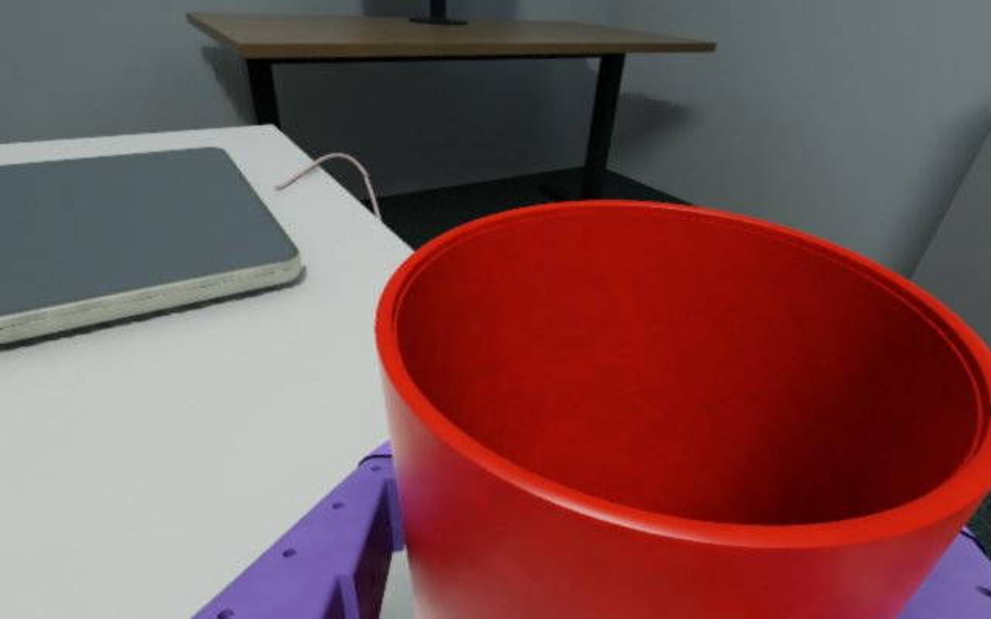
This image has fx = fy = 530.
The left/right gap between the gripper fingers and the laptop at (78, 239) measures 20 centimeters left.
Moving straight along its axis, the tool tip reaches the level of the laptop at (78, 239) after 17 centimeters.
